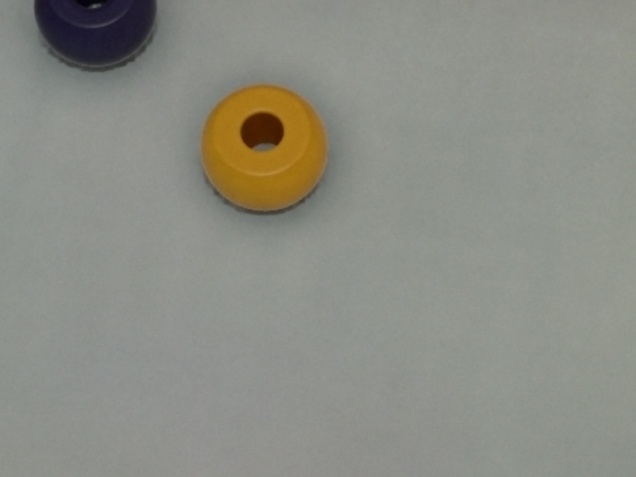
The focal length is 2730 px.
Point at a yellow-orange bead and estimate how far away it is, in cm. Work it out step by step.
Location: (235, 116)
Edge pixels: (219, 102), (308, 191)
Apparent size = √((308 − 219)² + (191 − 102)²) = 126 px
Physical size ≈ 3.1 cm
Distance from the camera = focal length × physical size ÷ apparent size = 2730 × 3.1 ÷ 126 = 67.2 cm
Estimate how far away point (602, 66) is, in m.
0.695
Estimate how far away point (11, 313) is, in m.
0.670
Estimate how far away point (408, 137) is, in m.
0.688
